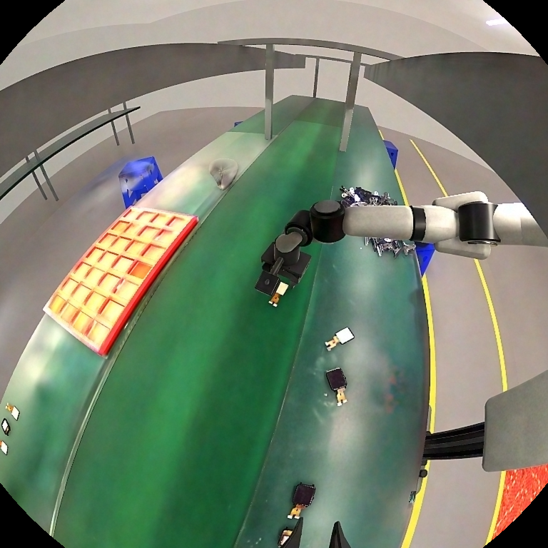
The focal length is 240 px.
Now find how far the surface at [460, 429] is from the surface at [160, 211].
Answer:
1246 millimeters
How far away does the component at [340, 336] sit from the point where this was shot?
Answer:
528 millimeters
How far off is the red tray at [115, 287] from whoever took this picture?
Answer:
566 millimeters
